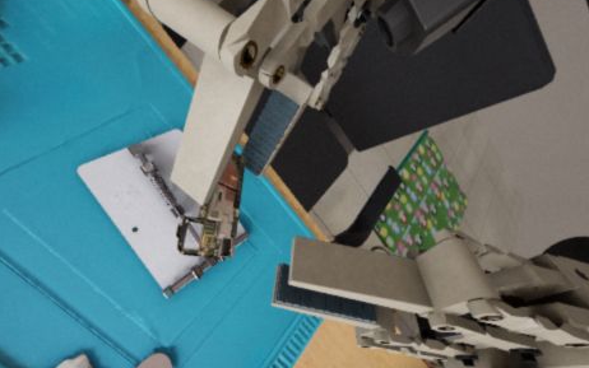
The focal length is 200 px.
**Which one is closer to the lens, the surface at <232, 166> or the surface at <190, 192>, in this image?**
The surface at <190, 192>

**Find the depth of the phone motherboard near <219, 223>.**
10.7 centimeters

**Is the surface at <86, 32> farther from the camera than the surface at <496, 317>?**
Yes

